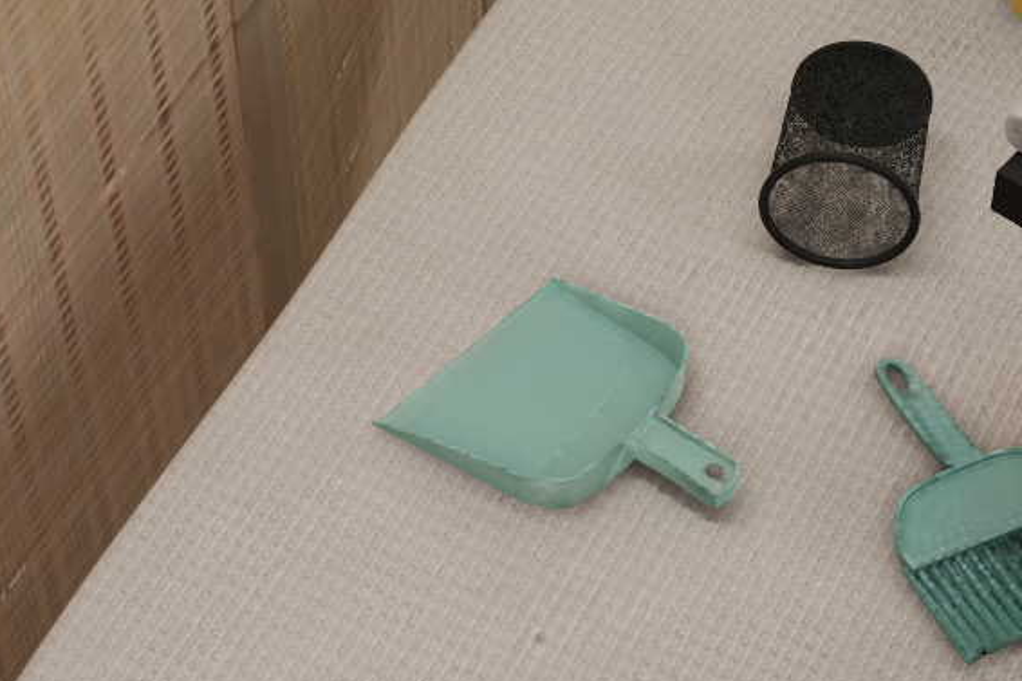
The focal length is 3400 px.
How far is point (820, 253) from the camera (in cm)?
191.1
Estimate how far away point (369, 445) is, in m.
1.84
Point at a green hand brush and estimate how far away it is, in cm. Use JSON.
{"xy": [970, 557], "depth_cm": 176.7}
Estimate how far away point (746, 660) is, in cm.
174.2
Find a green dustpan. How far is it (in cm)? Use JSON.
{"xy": [538, 394], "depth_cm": 185.8}
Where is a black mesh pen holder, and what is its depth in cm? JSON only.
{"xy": [844, 74], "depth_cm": 192.2}
